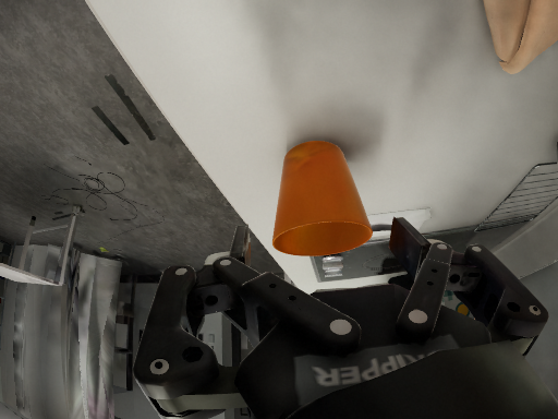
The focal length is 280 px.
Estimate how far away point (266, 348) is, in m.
0.073
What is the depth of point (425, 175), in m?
0.280
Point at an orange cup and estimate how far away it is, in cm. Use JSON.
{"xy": [315, 217], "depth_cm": 18.4}
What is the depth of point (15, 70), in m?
0.817
